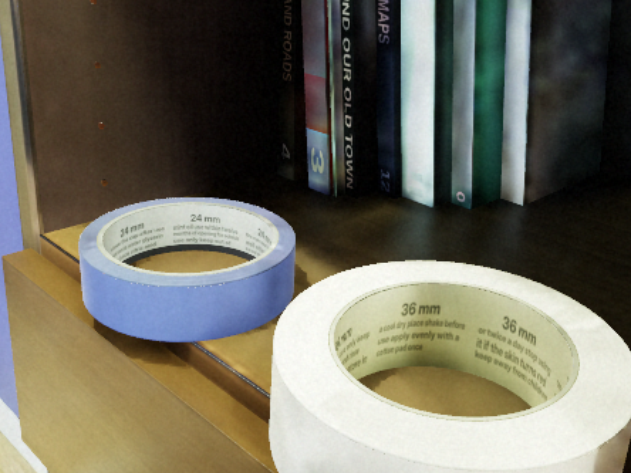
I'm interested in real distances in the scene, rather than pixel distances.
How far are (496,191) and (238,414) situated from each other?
253 millimetres

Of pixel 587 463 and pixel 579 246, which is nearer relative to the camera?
pixel 587 463

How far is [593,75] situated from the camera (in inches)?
18.86

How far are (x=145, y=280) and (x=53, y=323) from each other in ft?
0.306

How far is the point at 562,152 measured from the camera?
0.468 meters

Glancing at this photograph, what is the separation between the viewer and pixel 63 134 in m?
0.359

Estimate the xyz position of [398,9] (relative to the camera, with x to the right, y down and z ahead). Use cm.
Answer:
(4.9, -13.4, 40.9)

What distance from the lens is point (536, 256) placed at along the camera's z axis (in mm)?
376

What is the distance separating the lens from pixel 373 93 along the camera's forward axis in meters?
0.431

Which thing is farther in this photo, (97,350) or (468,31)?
(468,31)

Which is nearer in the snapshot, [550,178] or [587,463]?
[587,463]

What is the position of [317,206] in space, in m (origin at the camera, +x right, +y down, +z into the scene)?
(0.001, -0.018, 0.425)

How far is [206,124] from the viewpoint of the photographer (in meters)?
0.422

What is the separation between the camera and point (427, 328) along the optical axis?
0.271m

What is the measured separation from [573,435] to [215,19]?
0.304 m

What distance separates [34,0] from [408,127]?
219mm

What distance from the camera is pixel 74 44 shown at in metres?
0.347
